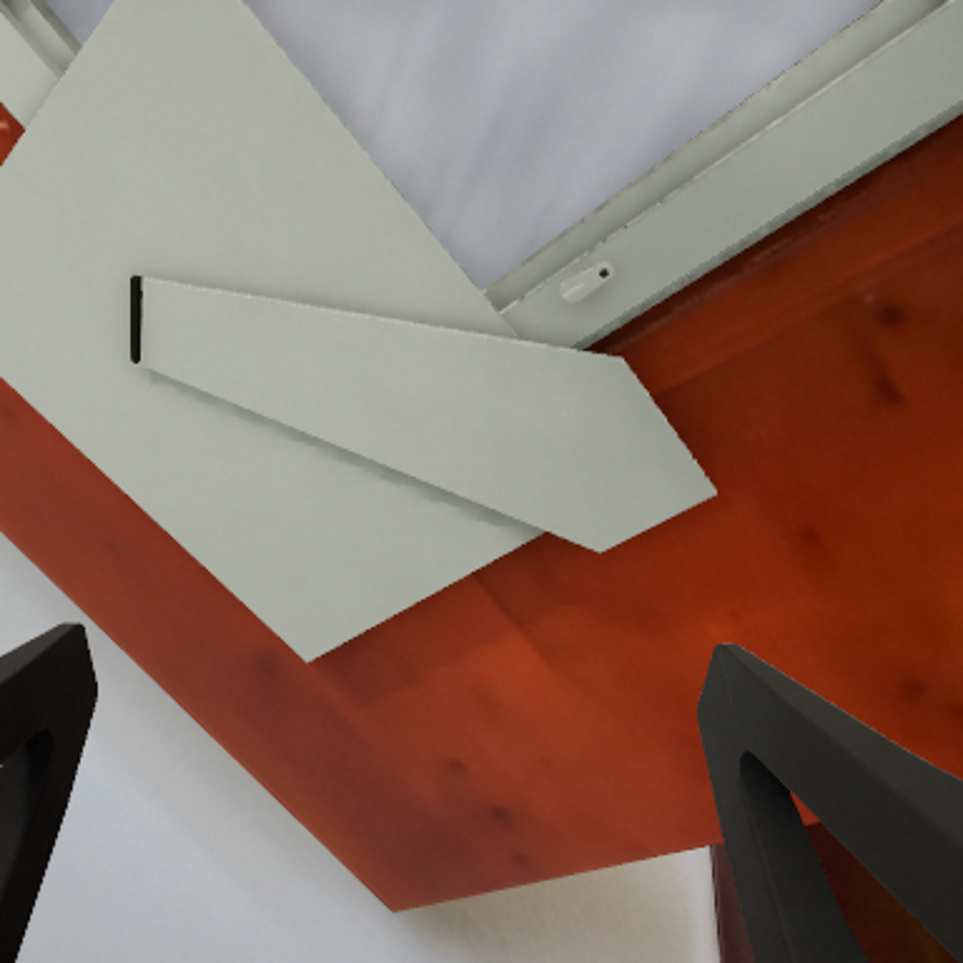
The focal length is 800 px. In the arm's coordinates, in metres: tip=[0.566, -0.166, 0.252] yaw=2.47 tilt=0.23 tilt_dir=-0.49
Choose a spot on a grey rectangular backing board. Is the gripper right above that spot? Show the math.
Grey rectangular backing board: at (249, 417)
Going straight down, the gripper lands at: (539, 257)
Offset right in the picture ≈ -0.116 m
Offset up in the picture ≈ -0.078 m
Picture right, in the arm's axes = (cos(yaw), sin(yaw)) = (cos(2.47), sin(2.47)) = (-0.783, 0.622)
Picture up, in the arm's axes = (-sin(yaw), cos(yaw)) = (-0.622, -0.783)
Move = offset right * picture right + offset up * picture up = -0.116 * (-0.783, 0.622) + (-0.078) * (-0.622, -0.783) = (0.139, -0.011) m
Target = tip + move = (0.566, -0.166) + (0.139, -0.011) = (0.705, -0.177) m
Distance to move = sqrt(0.139^2 + (-0.011)^2) = 0.139 m
Lined up (within 0.02 m)? 0.139 >= 0.02, so no
